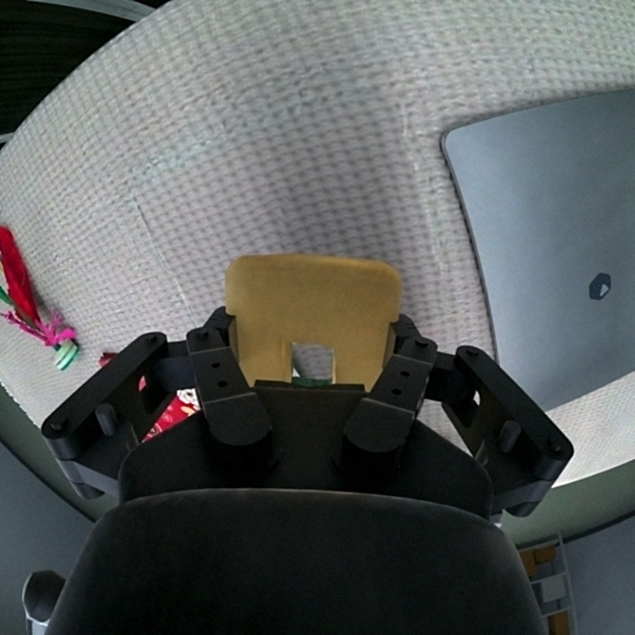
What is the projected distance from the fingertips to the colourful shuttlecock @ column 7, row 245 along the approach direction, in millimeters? 126 mm
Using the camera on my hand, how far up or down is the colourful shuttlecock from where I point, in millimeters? Up: 38 mm
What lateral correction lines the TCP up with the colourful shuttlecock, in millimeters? Left: 369 mm
